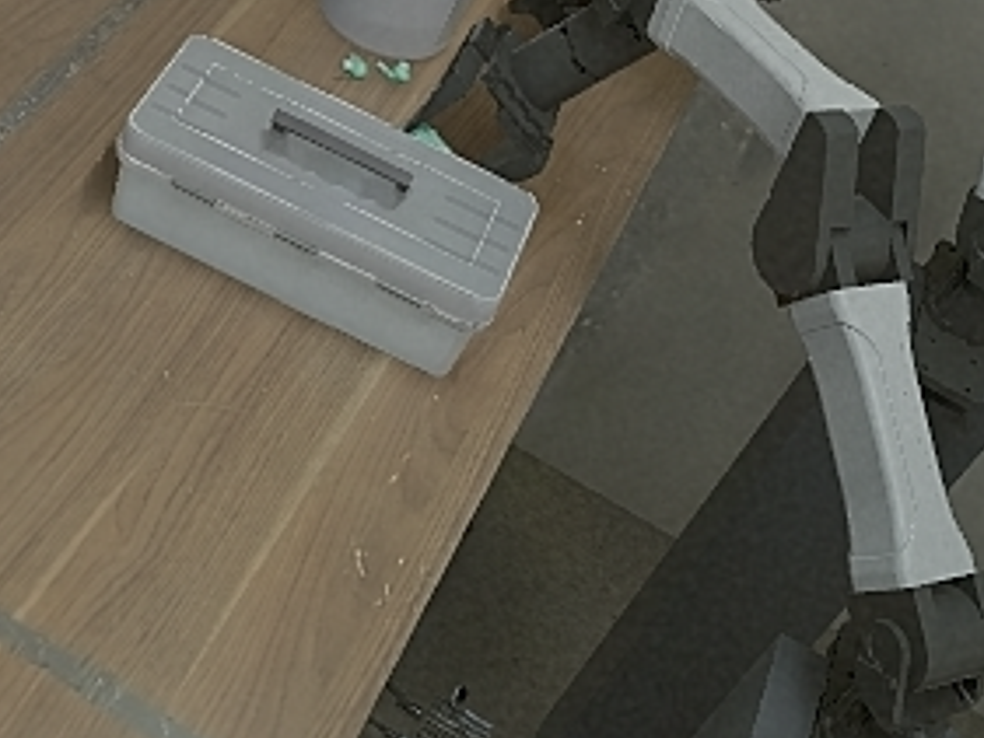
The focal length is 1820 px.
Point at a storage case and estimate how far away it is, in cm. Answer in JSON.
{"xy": [344, 187], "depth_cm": 136.9}
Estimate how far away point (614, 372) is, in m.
2.441
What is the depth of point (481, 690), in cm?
226.5
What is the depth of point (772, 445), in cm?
173.7
